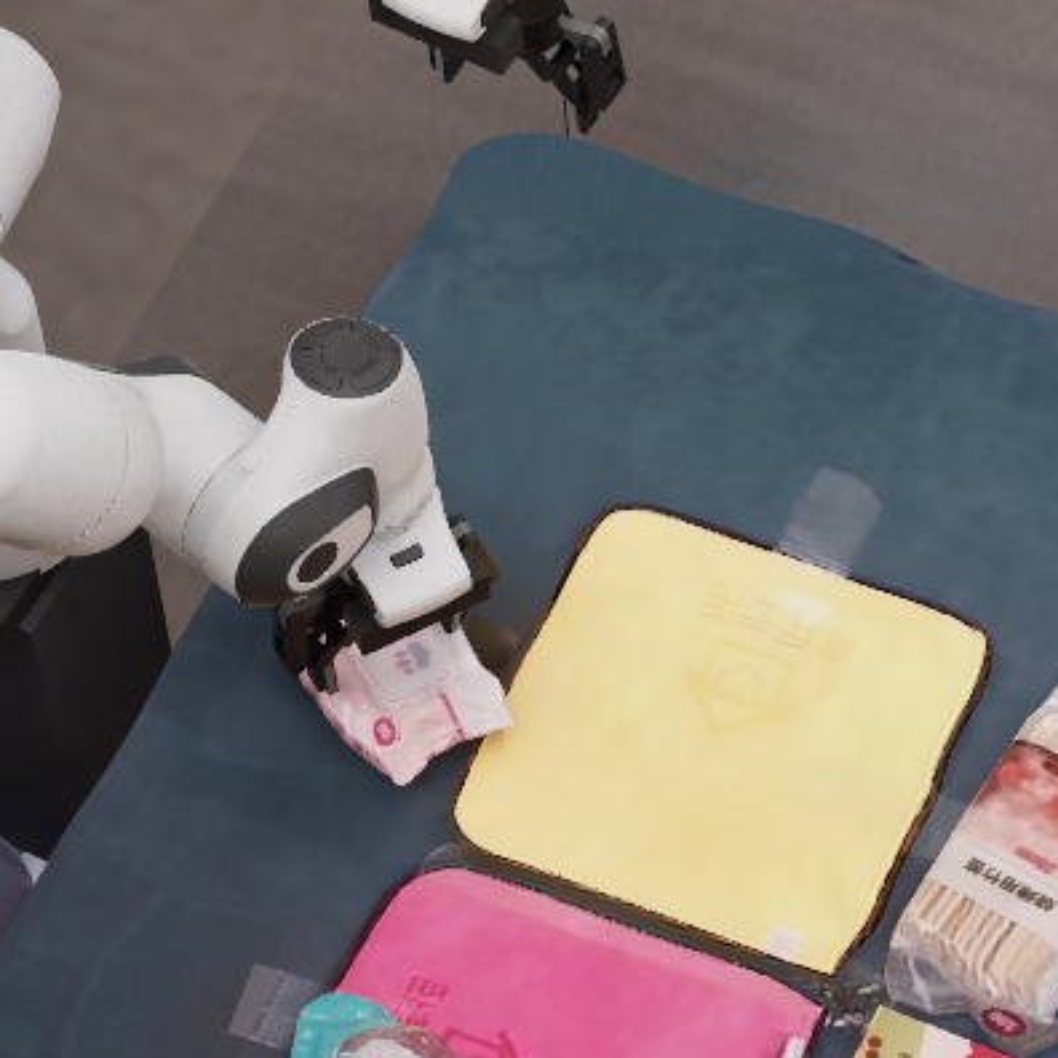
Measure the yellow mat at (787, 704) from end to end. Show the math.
Physical span ≈ 28.9 cm
Edges: (545, 616), (947, 762)
Span in the image = √((947 - 545)² + (762 - 616)²) = 428 px
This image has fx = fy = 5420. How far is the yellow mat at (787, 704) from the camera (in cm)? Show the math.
Distance from the camera = focal length · physical span / span in the image = 5420 · 28.9 / 428 = 366.0 cm
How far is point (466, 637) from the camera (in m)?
3.608
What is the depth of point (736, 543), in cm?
364.5
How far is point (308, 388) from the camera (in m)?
3.273
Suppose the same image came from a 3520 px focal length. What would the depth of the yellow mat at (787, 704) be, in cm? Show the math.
Distance from the camera = focal length · physical span / span in the image = 3520 · 28.9 / 428 = 237.7 cm
